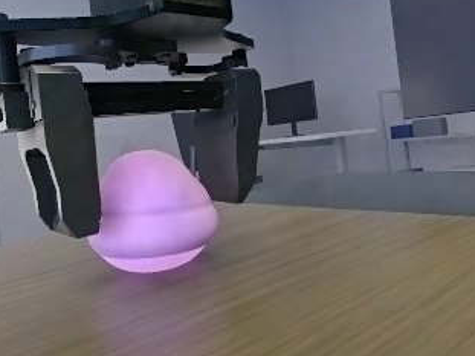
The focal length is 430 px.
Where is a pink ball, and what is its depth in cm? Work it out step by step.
Position in the image: (168, 200)
Edges: (105, 173), (191, 259)
Span in the image = sqrt((191 - 105)^2 + (259 - 173)^2) = 122 px
Physical span: about 4.0 cm
Depth = focal length * physical span / span in the image = 430 * 4.0 / 122 = 14.1 cm
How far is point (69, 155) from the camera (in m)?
0.120
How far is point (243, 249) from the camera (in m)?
0.163
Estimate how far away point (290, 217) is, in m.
0.215
